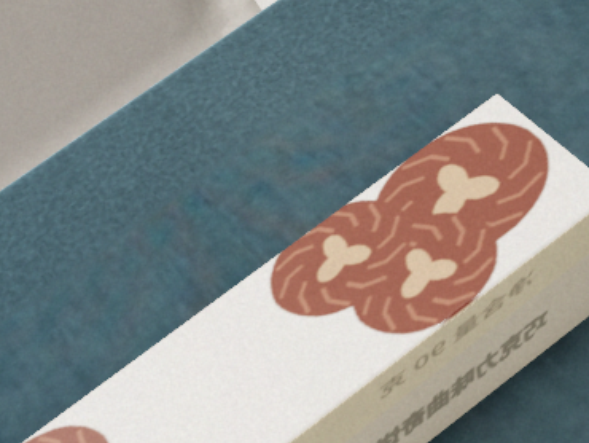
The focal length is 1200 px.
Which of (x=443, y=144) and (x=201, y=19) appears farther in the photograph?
(x=201, y=19)

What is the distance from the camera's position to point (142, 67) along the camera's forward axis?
556mm

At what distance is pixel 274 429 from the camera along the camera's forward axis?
0.826 ft

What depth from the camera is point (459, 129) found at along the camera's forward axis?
288mm

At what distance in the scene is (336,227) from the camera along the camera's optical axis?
27.9 centimetres

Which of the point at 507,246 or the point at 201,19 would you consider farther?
the point at 201,19

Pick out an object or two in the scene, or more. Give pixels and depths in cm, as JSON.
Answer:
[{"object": "long white box", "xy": [352, 368], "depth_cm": 25.6}]

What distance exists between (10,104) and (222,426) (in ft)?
0.998

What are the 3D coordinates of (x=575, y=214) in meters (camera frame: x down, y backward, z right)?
(-0.002, -0.265, 0.061)

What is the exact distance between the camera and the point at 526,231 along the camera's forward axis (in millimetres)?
266

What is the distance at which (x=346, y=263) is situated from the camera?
272 mm

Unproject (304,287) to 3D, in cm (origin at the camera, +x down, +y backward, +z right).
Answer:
(1.5, -27.1, 0.2)

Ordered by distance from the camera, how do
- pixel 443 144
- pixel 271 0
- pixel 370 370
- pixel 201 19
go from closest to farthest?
pixel 370 370 → pixel 443 144 → pixel 201 19 → pixel 271 0

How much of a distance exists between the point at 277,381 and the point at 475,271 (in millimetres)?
49

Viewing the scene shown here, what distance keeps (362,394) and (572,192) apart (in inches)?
2.58

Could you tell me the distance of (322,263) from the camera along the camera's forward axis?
274 millimetres

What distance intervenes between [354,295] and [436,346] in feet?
0.069

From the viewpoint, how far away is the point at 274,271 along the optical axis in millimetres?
276
